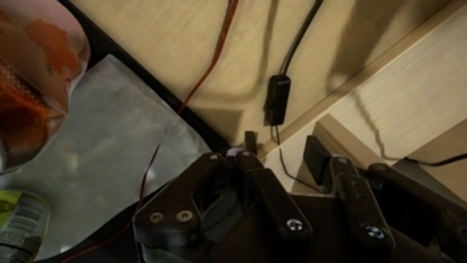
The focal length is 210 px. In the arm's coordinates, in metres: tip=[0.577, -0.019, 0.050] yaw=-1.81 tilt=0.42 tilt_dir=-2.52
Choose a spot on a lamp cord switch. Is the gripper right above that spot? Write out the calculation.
Lamp cord switch: pixel (276, 107)
Going straight down, the gripper lands at: (246, 95)
Error right in the image ~ 0.028 m
Error up in the image ~ -0.005 m
Image right, in the arm's axes = (cos(yaw), sin(yaw)) = (cos(-1.81), sin(-1.81)) = (-0.237, -0.972)
Image up, in the arm's axes = (-sin(yaw), cos(yaw)) = (0.972, -0.237)
Move = error right * image right + error up * image up = 0.028 * (-0.237, -0.972) + (-0.005) * (0.972, -0.237) = (-0.011, -0.026) m
New position = tip + move = (0.577, -0.019) + (-0.011, -0.026) = (0.566, -0.045) m
Length of the move = sqrt((-0.011)**2 + (-0.026)**2) = 0.028 m
Lined up (within 0.02 m)? 0.028 >= 0.02, so no
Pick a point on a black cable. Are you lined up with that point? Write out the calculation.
Black cable: pixel (447, 162)
Going straight down, the gripper lands at: (246, 95)
Error right in the image ~ 0.245 m
Error up in the image ~ -0.071 m
Image right, in the arm's axes = (cos(yaw), sin(yaw)) = (cos(-1.81), sin(-1.81)) = (-0.237, -0.972)
Image up, in the arm's axes = (-sin(yaw), cos(yaw)) = (0.972, -0.237)
Move = error right * image right + error up * image up = 0.245 * (-0.237, -0.972) + (-0.071) * (0.972, -0.237) = (-0.127, -0.221) m
New position = tip + move = (0.577, -0.019) + (-0.127, -0.221) = (0.450, -0.240) m
Length of the move = sqrt((-0.127)**2 + (-0.221)**2) = 0.255 m
Lined up (within 0.02 m)? 0.255 >= 0.02, so no
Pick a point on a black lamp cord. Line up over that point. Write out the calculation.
Black lamp cord: pixel (312, 15)
Going straight down, the gripper lands at: (246, 95)
Error right in the image ~ 0.054 m
Error up in the image ~ 0.080 m
Image right, in the arm's axes = (cos(yaw), sin(yaw)) = (cos(-1.81), sin(-1.81)) = (-0.237, -0.972)
Image up, in the arm's axes = (-sin(yaw), cos(yaw)) = (0.972, -0.237)
Move = error right * image right + error up * image up = 0.054 * (-0.237, -0.972) + 0.080 * (0.972, -0.237) = (0.065, -0.071) m
New position = tip + move = (0.577, -0.019) + (0.065, -0.071) = (0.642, -0.090) m
Length of the move = sqrt(0.065**2 + (-0.071)**2) = 0.096 m
Lined up already (within 0.02 m)? 0.096 >= 0.02, so no
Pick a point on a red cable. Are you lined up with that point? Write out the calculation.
Red cable: pixel (235, 2)
Going straight down, the gripper lands at: (246, 95)
Error right in the image ~ -0.023 m
Error up in the image ~ 0.090 m
Image right, in the arm's axes = (cos(yaw), sin(yaw)) = (cos(-1.81), sin(-1.81)) = (-0.237, -0.972)
Image up, in the arm's axes = (-sin(yaw), cos(yaw)) = (0.972, -0.237)
Move = error right * image right + error up * image up = -0.023 * (-0.237, -0.972) + 0.090 * (0.972, -0.237) = (0.093, 0.001) m
New position = tip + move = (0.577, -0.019) + (0.093, 0.001) = (0.670, -0.018) m
Length of the move = sqrt(0.093**2 + 0.001**2) = 0.093 m
Lined up (within 0.02 m)? 0.093 >= 0.02, so no
